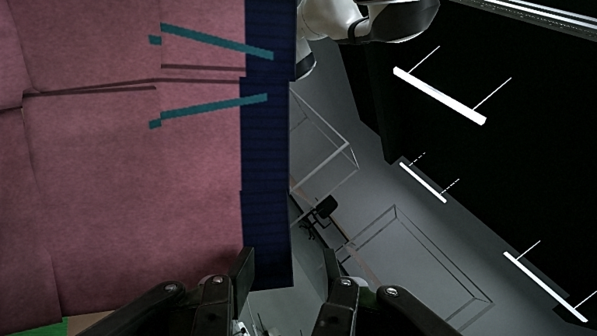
3D dist the spot at pixel x=67, y=44 to the spot at pixel x=214, y=310: 0.176 metres
nearest pick (the spot at pixel x=144, y=306, the spot at pixel x=68, y=162): the spot at pixel x=144, y=306
the spot at pixel x=402, y=35 distance from lens: 0.377 metres
the spot at pixel x=67, y=44 depth: 0.146 metres
farther of the spot at pixel x=214, y=310 and the spot at pixel x=267, y=124: the spot at pixel x=267, y=124
the spot at pixel x=69, y=42 camera distance: 0.146 metres
distance the spot at pixel x=68, y=162 to the spot at pixel x=69, y=42: 0.073 metres
